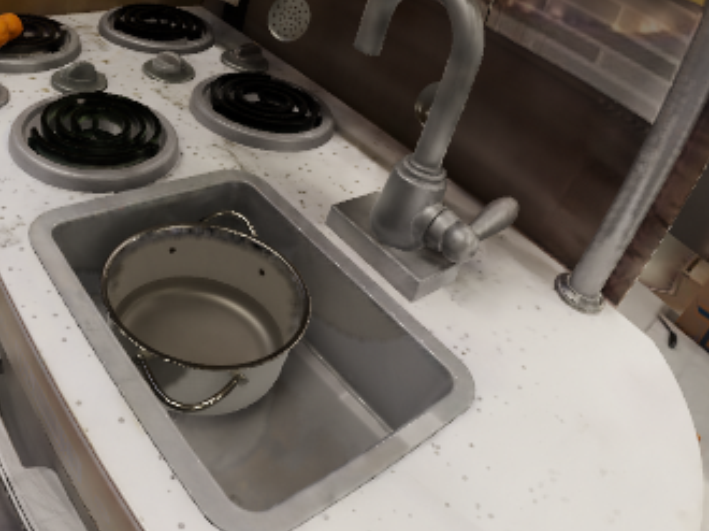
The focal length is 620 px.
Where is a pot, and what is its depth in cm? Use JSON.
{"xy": [203, 319], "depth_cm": 43.7}
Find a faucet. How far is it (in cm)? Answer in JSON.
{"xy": [374, 16], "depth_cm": 40.3}
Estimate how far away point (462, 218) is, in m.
0.498
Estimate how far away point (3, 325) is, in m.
0.387
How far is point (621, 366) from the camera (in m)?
0.384
